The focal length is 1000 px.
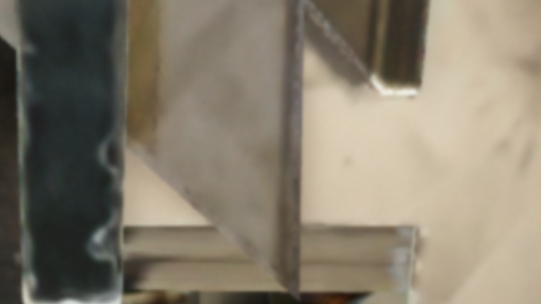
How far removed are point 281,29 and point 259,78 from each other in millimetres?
11

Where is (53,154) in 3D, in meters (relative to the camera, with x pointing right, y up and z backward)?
(-0.044, -0.001, -0.199)

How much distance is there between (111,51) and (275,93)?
0.117 feet

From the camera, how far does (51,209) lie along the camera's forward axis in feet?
0.67

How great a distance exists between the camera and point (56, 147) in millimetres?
199

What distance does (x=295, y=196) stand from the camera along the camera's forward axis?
0.705 feet

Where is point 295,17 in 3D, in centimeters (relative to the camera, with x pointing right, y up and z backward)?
(0.5, 2.7, -20.2)

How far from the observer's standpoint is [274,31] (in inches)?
7.98

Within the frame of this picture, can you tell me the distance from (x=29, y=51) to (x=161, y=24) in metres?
0.03

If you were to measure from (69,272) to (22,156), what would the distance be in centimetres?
2.8

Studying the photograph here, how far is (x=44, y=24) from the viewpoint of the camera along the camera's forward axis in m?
0.19

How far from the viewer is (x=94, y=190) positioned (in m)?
0.20

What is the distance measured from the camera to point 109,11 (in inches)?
7.45

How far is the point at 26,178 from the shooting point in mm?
201

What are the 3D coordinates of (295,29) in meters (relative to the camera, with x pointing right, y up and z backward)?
(0.005, 0.024, -0.203)

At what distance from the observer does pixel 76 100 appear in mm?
195
